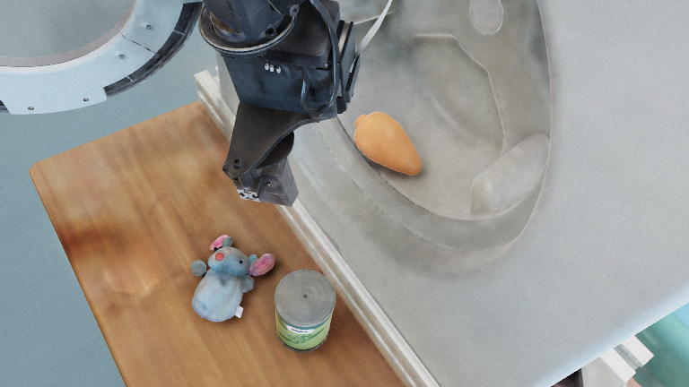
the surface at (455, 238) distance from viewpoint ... 30.4 centimeters
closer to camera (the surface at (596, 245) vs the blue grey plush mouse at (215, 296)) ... the surface at (596, 245)
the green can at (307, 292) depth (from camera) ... 36.1 centimeters
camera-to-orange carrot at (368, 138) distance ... 35.6 centimeters
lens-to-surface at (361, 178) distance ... 37.5 centimeters
